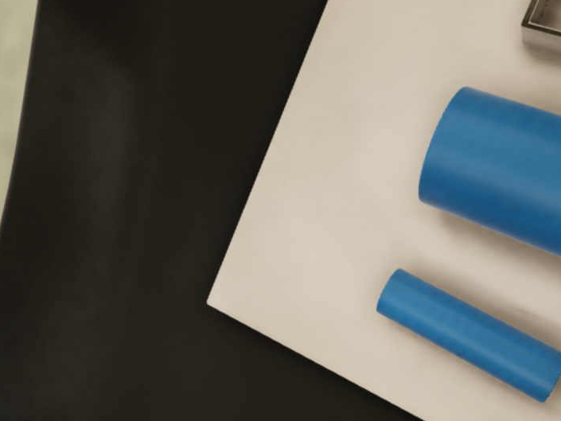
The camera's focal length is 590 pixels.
Prompt: From the camera, how far is pixel [106, 201], in centimetres? Answer in JSON.
Response: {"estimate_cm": 22.9}

Prompt: Looking at this photo, would you say the thin blue cylinder at pixel [540, 369] is nearer to the camera than pixel [88, 208]? Answer in JSON.
Response: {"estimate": true}

Prompt: How far into the scene is pixel [216, 309], counting from the camera, in centimetres? Answer in JSON.
Response: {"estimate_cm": 20.5}

Prompt: In terms of distance to the camera, which is greater: pixel [307, 331] or pixel [213, 83]? Answer in JSON.
Response: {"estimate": "pixel [213, 83]"}

